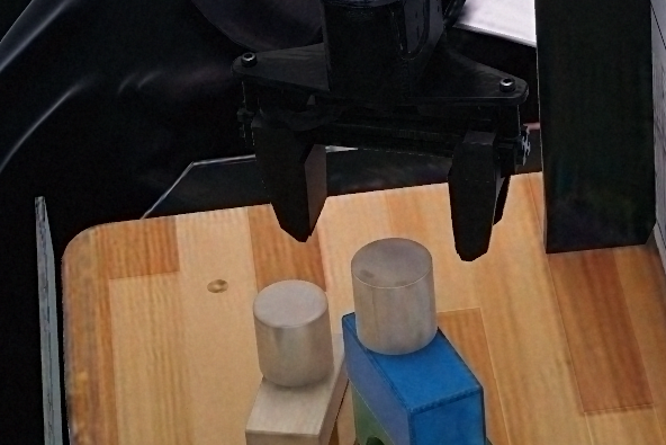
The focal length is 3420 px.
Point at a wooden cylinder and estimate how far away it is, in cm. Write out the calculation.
Position in the image: (407, 311)
Endpoints: (389, 237), (398, 354)
Apparent size = √((398 - 389)² + (354 - 237)²) = 117 px
Actual size ≈ 4.1 cm
Depth = focal length × actual size / apparent size = 3420 × 4.1 / 117 = 119.8 cm
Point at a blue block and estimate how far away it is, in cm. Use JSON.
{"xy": [452, 409], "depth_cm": 117.3}
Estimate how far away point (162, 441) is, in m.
1.34
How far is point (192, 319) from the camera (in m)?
1.40
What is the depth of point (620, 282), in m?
1.40
